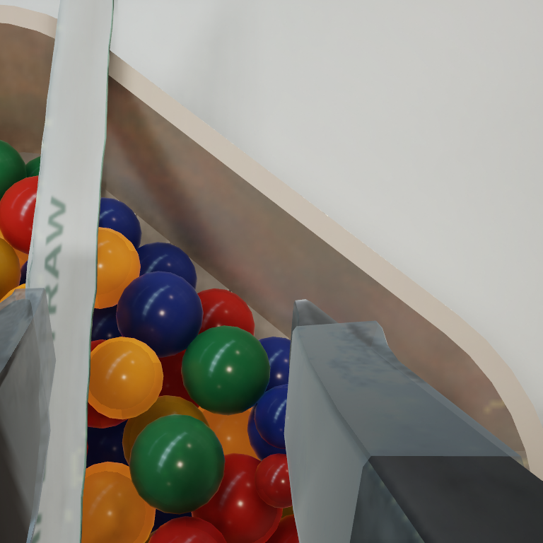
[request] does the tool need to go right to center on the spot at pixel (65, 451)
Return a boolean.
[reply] false
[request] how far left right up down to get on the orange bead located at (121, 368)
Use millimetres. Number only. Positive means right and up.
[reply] (-9, -29)
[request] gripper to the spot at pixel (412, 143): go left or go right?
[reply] right
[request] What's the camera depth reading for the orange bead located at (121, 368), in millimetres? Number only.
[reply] 122
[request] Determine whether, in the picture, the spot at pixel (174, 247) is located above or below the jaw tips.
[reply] above
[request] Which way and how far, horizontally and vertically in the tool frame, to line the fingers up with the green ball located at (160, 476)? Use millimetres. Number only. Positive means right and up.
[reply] (-1, -41)
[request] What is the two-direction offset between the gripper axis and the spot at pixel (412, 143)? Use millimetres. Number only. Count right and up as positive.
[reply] (68, -17)
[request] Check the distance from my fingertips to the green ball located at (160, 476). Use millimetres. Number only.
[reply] 43
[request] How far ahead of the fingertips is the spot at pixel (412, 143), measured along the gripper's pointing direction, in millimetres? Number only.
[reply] 113
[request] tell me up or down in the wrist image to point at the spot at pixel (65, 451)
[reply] down
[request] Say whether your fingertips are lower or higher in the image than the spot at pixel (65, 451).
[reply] higher
